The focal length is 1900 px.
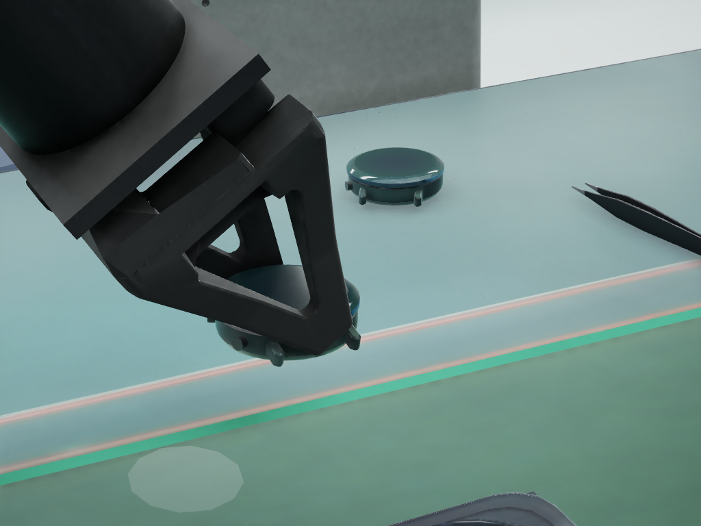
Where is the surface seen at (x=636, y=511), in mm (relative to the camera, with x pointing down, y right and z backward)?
(80, 92, -613)

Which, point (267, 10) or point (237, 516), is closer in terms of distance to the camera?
point (237, 516)

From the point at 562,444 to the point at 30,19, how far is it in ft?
0.872

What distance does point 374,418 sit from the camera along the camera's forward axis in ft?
2.211

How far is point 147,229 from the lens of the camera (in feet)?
1.613

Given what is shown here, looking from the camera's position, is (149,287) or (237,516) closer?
(149,287)

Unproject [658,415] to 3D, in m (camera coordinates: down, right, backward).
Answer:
(0.054, 0.109, -0.671)

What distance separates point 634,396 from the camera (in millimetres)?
685

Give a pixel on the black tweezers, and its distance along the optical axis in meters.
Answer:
(688, 238), 0.792 meters

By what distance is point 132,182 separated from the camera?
477mm

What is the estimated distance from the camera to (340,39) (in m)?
0.992

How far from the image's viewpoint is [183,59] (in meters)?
0.498

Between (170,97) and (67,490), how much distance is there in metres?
0.193

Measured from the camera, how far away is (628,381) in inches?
27.37

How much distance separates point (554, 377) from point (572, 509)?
0.092 m

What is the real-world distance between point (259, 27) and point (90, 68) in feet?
1.606

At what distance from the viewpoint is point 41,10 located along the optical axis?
474 mm

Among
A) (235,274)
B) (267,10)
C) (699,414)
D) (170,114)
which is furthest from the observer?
(267,10)
